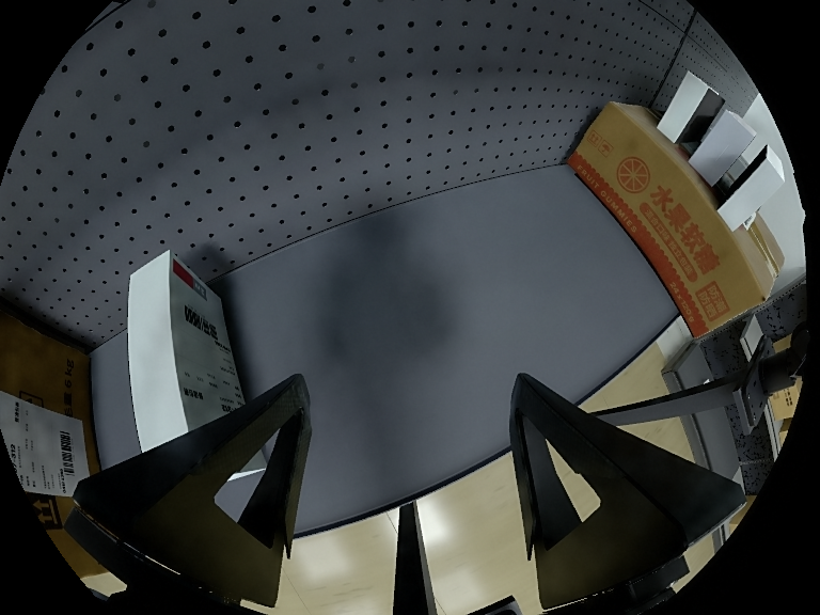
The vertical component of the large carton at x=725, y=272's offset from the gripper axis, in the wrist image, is 0.6 inches up.
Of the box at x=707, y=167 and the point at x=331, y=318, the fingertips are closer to the point at x=331, y=318.
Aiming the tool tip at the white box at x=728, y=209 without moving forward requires 13.8 inches to the right and 3.3 inches up.
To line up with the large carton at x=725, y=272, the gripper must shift right.
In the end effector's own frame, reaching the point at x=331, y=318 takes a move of 2.8 inches to the left, 2.5 inches down and 6.2 inches forward.
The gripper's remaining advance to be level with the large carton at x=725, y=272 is 4.8 inches.
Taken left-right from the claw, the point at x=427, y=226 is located 0.7 inches to the right.
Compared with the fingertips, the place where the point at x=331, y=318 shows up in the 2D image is higher.
